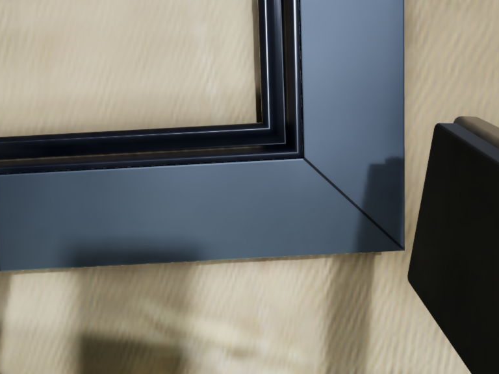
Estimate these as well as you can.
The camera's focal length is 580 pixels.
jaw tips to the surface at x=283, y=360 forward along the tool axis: 1in
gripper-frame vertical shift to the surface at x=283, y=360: 2in down
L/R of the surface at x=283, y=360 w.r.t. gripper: right
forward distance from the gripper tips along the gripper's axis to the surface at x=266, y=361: 1in
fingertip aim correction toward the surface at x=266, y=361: 1in right / 2in down
